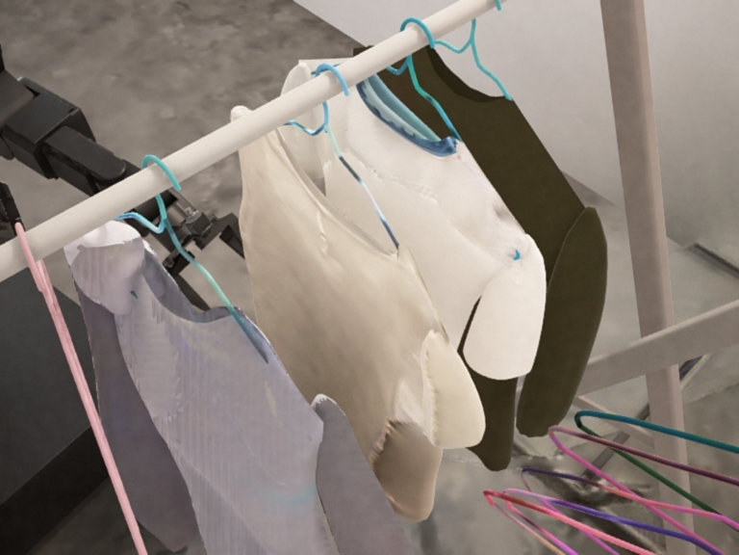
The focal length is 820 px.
<question>As seen in the photo, which lies farther from the camera: the metal clothes rack located at (633, 99) or the pink clothes hanger located at (86, 400)?
[1] the metal clothes rack [2] the pink clothes hanger</question>
<answer>1</answer>
<question>What's the z-distance of the spot at (302, 476) from the camera?
[1] 39.0 centimeters [2] 70.4 centimeters</question>
<answer>2</answer>
<question>Please report the distance between the lens and the wire hanger located at (577, 422).
[1] 70.1 centimeters [2] 37.5 centimeters</question>
<answer>1</answer>
<question>how far is the wire hanger located at (577, 422) from the metal clothes rack located at (633, 99) in real life
[1] 65.3 centimeters [2] 94.5 centimeters [3] 45.2 centimeters</question>
<answer>3</answer>
<question>Any idea how far the spot at (356, 320) is from the pink clothes hanger located at (86, 400)?
[1] 34.4 centimeters [2] 24.5 centimeters</question>
<answer>1</answer>
